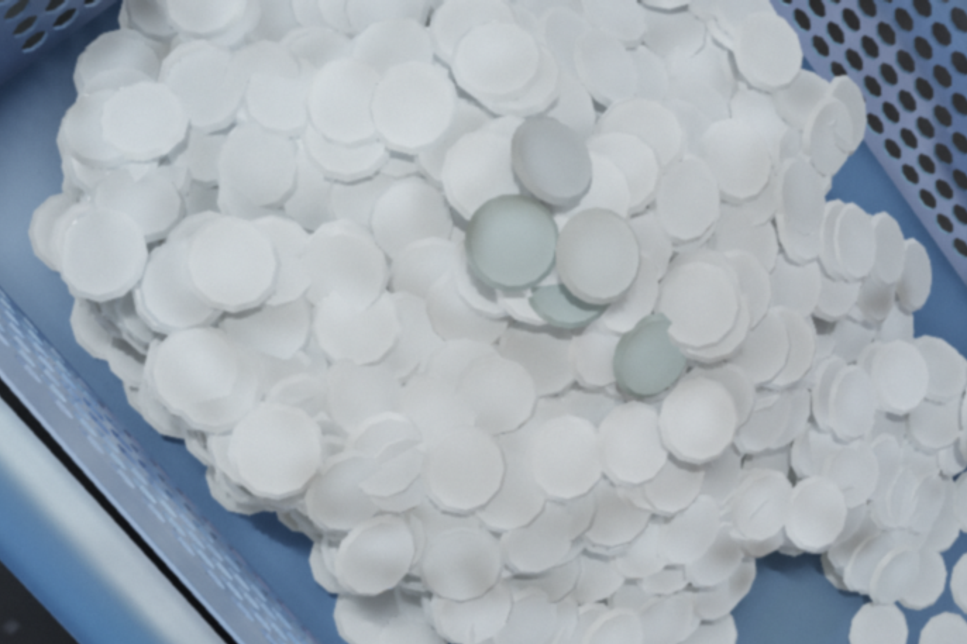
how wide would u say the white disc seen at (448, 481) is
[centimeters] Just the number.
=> 1.5
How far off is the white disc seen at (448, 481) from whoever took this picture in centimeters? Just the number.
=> 20.6
